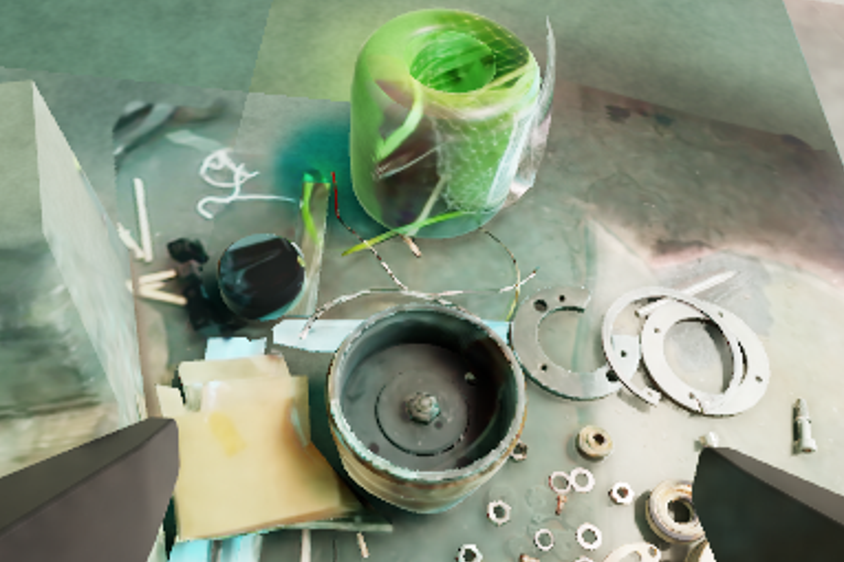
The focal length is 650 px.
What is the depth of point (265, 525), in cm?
31.5
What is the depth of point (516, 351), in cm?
40.3
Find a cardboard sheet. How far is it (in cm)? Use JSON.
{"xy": [247, 490], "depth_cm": 31.9}
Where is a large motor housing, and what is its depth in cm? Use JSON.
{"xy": [391, 400], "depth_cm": 33.9}
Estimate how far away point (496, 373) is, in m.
0.342
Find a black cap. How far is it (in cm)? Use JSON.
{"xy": [276, 281], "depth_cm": 39.4}
